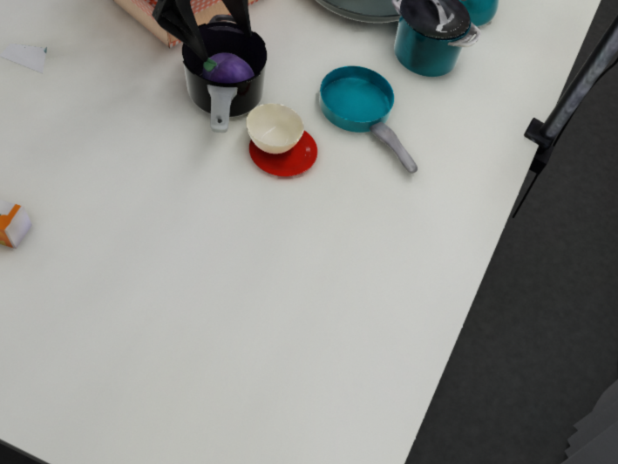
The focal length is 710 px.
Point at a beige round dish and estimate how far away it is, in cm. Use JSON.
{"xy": [267, 119], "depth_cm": 101.4}
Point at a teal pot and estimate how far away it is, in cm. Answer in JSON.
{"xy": [426, 53], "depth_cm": 111.0}
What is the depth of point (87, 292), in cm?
84.3
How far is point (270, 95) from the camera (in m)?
1.066
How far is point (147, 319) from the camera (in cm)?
84.0
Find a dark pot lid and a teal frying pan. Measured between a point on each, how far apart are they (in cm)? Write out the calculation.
Dark pot lid: at (447, 14), depth ≈ 110.5 cm
Teal frying pan: at (353, 110), depth ≈ 108.1 cm
Gap in the image plane ≈ 21.2 cm
Depth gap = 110.5 − 108.1 = 2.4 cm
Distance = √(gap in the image plane² + depth gap²) = √(21.2² + 2.4²) = 21.3 cm
